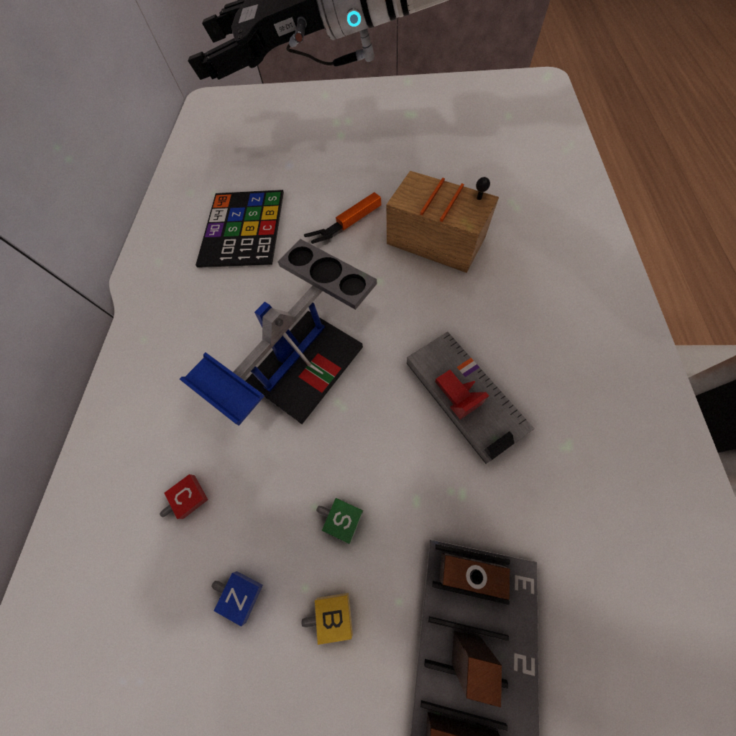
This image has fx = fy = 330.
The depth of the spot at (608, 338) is 322 mm.
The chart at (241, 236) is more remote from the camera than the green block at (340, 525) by 141 mm.
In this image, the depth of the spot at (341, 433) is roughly 300 mm.
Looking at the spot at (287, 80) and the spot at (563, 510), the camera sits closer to the spot at (563, 510).
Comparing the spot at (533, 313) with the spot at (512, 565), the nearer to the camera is the spot at (512, 565).
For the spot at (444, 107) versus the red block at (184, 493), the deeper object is the spot at (444, 107).
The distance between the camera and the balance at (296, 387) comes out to 312 mm.
